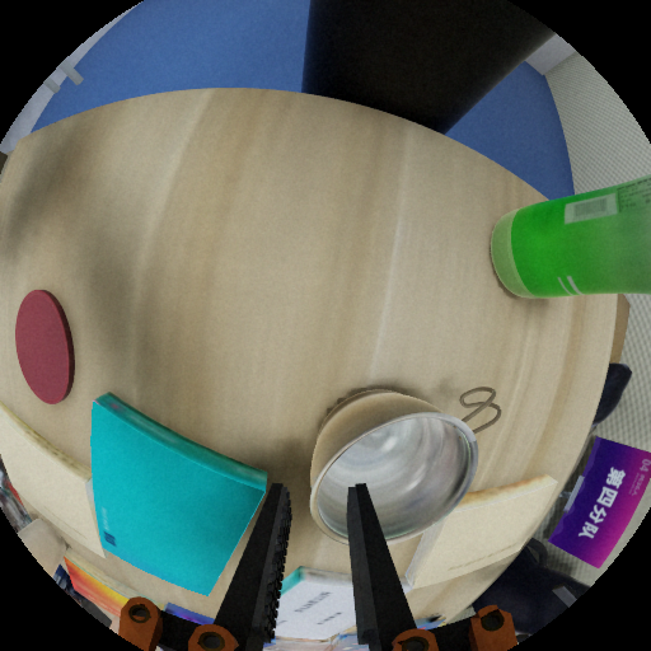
Could you tell me how far apart the teal book located at x=171, y=491 and the red round coaster located at x=43, y=341 really are?

5.9 inches

How far off is the steel bowl located at x=415, y=459 from whoever took this picture?

5.7 inches

what is distance of the beige booklet located at x=473, y=544 to the camera

6.2 inches

Guess how far the teal book located at x=171, y=491 is from the lens.

4.7 inches

Is the green plastic bottle located at x=596, y=247 at a shallower depth than the red round coaster located at x=43, y=341?

Yes

how far is the green plastic bottle located at x=596, y=247 from the beige booklet located at x=473, y=544 in real life

10.7 inches

How far does pixel x=542, y=226 lie from the point of view of this shot?

3.9 inches

